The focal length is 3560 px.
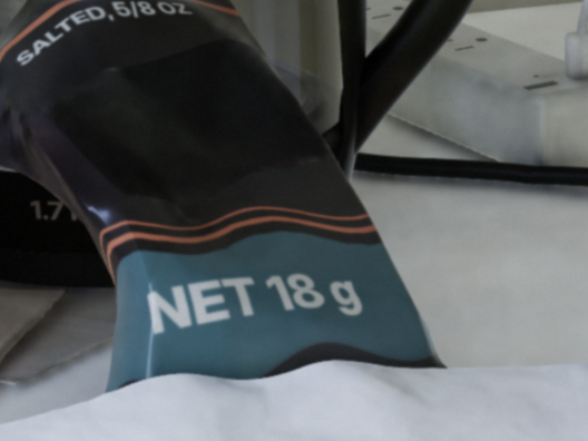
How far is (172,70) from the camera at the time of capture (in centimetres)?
107.4

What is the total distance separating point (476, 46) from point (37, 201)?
23.4 cm

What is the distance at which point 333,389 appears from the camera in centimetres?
100.5

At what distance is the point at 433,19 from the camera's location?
1.187 metres

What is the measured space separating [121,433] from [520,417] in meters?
0.116

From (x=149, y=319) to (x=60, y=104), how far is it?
0.268 ft

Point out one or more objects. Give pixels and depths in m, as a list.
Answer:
- snack bag (268, 244): 1.040 m

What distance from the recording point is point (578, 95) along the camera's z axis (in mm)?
1264

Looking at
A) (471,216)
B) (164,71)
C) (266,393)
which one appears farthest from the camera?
(471,216)

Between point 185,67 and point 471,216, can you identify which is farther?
point 471,216

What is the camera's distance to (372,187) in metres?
1.266

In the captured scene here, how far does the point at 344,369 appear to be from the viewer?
1.013 metres

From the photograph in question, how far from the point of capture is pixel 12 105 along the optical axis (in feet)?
3.475

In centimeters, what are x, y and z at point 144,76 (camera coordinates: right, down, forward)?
(-4.5, -4.3, 106.7)

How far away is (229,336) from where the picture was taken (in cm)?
101.1

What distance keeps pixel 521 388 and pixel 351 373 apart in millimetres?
53

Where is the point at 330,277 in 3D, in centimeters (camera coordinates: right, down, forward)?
(1.1, 1.7, 104.1)

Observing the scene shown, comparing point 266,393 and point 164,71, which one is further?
point 164,71
